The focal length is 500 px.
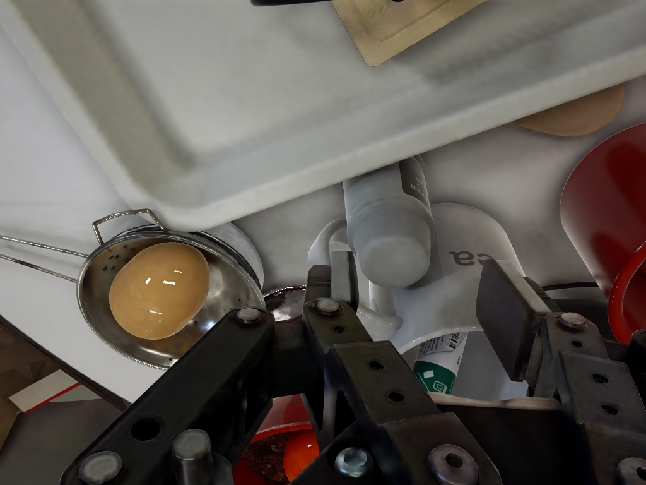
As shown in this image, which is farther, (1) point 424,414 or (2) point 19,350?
(2) point 19,350

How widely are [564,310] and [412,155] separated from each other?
0.487ft

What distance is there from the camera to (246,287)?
0.944 ft

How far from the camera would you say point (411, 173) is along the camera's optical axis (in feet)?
0.763

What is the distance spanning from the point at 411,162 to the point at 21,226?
0.223m

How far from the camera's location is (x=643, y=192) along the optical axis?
0.206m

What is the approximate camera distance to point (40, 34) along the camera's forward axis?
200 millimetres

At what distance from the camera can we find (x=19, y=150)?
26.2 cm

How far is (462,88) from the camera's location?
0.217m

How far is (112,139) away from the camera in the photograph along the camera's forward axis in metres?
0.224

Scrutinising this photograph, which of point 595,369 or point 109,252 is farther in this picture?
point 109,252

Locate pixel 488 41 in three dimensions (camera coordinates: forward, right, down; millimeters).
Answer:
(219, 72, -87)

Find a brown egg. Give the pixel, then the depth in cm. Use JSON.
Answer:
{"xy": [144, 311], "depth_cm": 25.1}

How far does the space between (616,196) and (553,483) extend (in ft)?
0.584

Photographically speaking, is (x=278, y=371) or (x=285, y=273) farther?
(x=285, y=273)

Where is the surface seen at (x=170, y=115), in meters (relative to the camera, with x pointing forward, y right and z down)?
(0.243, -0.074, -0.061)

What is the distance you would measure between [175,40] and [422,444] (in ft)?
0.682

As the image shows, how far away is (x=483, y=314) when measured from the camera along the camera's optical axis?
16.0 centimetres
